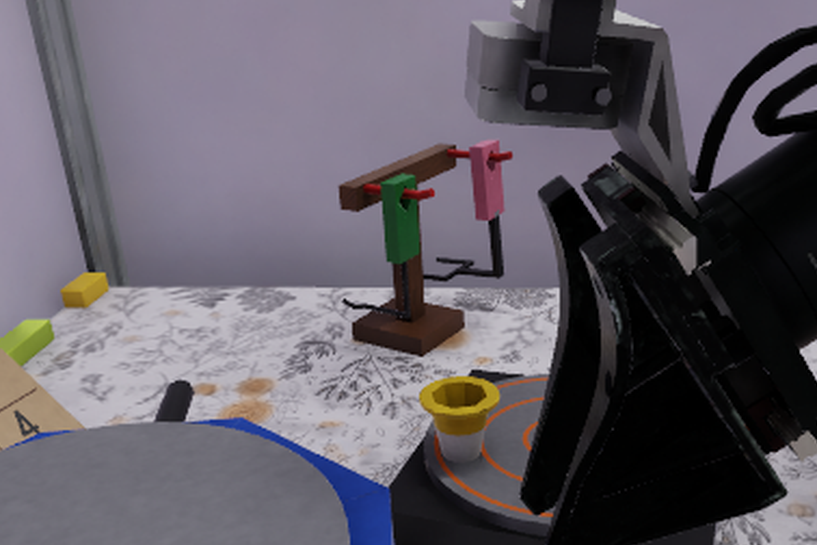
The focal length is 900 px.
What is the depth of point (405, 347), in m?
0.72
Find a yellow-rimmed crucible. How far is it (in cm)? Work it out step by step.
Location: (454, 433)
Edges: (459, 376), (459, 462)
Span in pixels = 462 - 376 = 86 px
True span ~ 4.9 cm
Depth = focal length * true span / span in pixels = 900 * 4.9 / 86 = 51.3 cm
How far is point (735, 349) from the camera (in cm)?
26.7
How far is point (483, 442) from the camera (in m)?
0.53
